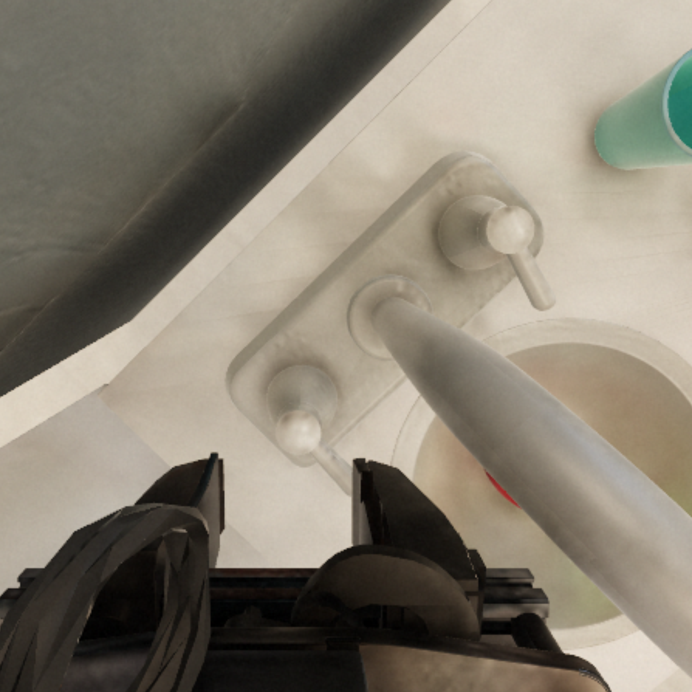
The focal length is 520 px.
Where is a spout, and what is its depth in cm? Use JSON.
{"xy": [635, 537], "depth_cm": 7.9}
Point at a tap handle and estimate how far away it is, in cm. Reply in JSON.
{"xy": [296, 389], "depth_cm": 20.1}
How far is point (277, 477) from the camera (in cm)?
24.7
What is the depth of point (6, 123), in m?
0.127
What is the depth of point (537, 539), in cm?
29.4
